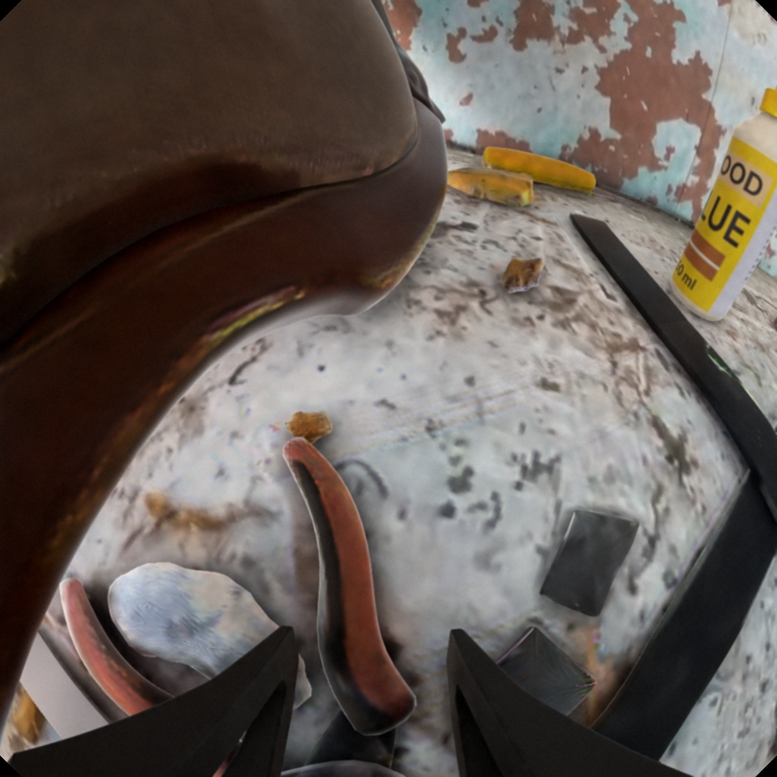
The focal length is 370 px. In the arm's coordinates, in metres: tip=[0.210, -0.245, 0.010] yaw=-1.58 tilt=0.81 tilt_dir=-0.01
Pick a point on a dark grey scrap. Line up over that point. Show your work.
Dark grey scrap: at (591, 581)
Spot straight below the gripper: (372, 645)
Offset right in the picture ≈ 0.074 m
Offset up in the picture ≈ 0.014 m
Picture right, in the arm's axes = (cos(yaw), sin(yaw)) = (cos(-1.58), sin(-1.58)) = (-0.009, -1.000)
Picture up, in the arm's axes = (-sin(yaw), cos(yaw)) = (1.000, -0.009)
Move = offset right × picture right + offset up × picture up = 0.074 × (-0.009, -1.000) + 0.014 × (1.000, -0.009) = (0.013, -0.074) m
Goal = tip + move = (0.210, -0.245) + (0.013, -0.074) = (0.223, -0.319) m
Distance to move = √(0.013² + (-0.074)²) = 0.075 m
Lined up to begin with (within 0.02 m)? 0.075 ≥ 0.02, so no
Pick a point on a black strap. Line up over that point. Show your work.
Black strap: at (728, 570)
Spot straight below the gripper: (372, 645)
Offset right in the picture ≈ 0.145 m
Offset up in the picture ≈ 0.000 m
Picture right, in the arm's axes = (cos(yaw), sin(yaw)) = (cos(-1.58), sin(-1.58)) = (-0.009, -1.000)
Picture up, in the arm's axes = (-sin(yaw), cos(yaw)) = (1.000, -0.009)
Move = offset right × picture right + offset up × picture up = 0.145 × (-0.009, -1.000) + 0.000 × (1.000, -0.009) = (-0.001, -0.145) m
Goal = tip + move = (0.210, -0.245) + (-0.001, -0.145) = (0.209, -0.390) m
Distance to move = √((-0.001)² + (-0.145)²) = 0.145 m
Lined up to begin with (within 0.02 m)? 0.145 ≥ 0.02, so no
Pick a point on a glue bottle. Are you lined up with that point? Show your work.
Glue bottle: at (717, 234)
Spot straight below the gripper: (372, 645)
Offset right in the picture ≈ 0.217 m
Offset up in the picture ≈ 0.178 m
Picture right, in the arm's axes = (cos(yaw), sin(yaw)) = (cos(-1.58), sin(-1.58)) = (-0.009, -1.000)
Picture up, in the arm's axes = (-sin(yaw), cos(yaw)) = (1.000, -0.009)
Move = offset right × picture right + offset up × picture up = 0.217 × (-0.009, -1.000) + 0.178 × (1.000, -0.009) = (0.176, -0.219) m
Goal = tip + move = (0.210, -0.245) + (0.176, -0.219) = (0.386, -0.464) m
Distance to move = √(0.176² + (-0.219)²) = 0.281 m
Lined up (within 0.02 m)? 0.281 ≥ 0.02, so no
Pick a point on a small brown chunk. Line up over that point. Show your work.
Small brown chunk: at (516, 281)
Spot straight below the gripper: (372, 645)
Offset right in the picture ≈ 0.076 m
Offset up in the picture ≈ 0.169 m
Picture right, in the arm's axes = (cos(yaw), sin(yaw)) = (cos(-1.58), sin(-1.58)) = (-0.009, -1.000)
Picture up, in the arm's axes = (-sin(yaw), cos(yaw)) = (1.000, -0.009)
Move = offset right × picture right + offset up × picture up = 0.076 × (-0.009, -1.000) + 0.169 × (1.000, -0.009) = (0.168, -0.078) m
Goal = tip + move = (0.210, -0.245) + (0.168, -0.078) = (0.378, -0.323) m
Distance to move = √(0.168² + (-0.078)²) = 0.185 m
Lined up to begin with (within 0.02 m)? 0.185 ≥ 0.02, so no
